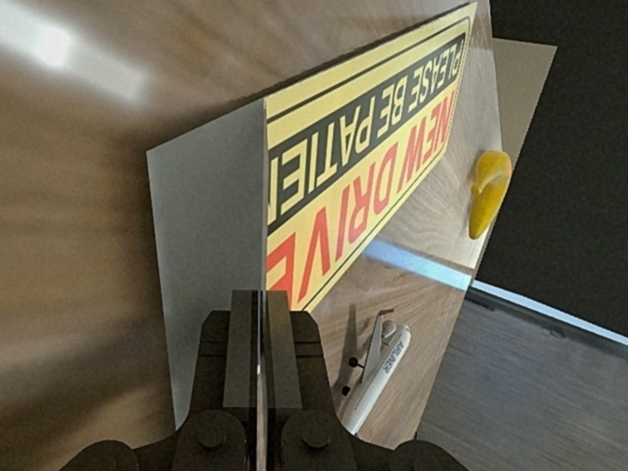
how far behind pixel (188, 469), depth-wise, is the yellow banana seen at (488, 176)? 45.1 centimeters
Could you estimate how far pixel (211, 360) is from the camera? 10.9 centimeters
I'm trying to tell which is farther from the camera, pixel (253, 90) or pixel (423, 143). Pixel (423, 143)
Less than 12 centimeters from the camera: is that where pixel (447, 68) is? Write 1 for yes and 0 for no. 0
Give me the depth of pixel (3, 182). 6.8 centimeters
What distance separates pixel (364, 442) from the camera? 9.7 centimeters
